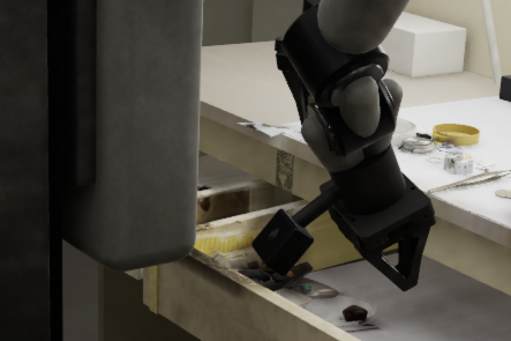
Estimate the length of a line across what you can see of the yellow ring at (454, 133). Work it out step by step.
True span ≈ 5.8 cm
Endpoints: (432, 130), (479, 138)
Apparent span = √((479 − 432)² + (138 − 130)²) = 48 px
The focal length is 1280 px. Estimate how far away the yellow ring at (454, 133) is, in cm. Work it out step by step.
Depth = focal length × true span ÷ apparent span = 1280 × 5.8 ÷ 48 = 154.7 cm
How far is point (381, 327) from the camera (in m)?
1.450
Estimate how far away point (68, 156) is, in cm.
105.8
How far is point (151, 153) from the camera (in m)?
1.061
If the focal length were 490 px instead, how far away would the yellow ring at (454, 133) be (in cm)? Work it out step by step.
Depth = focal length × true span ÷ apparent span = 490 × 5.8 ÷ 48 = 59.2 cm
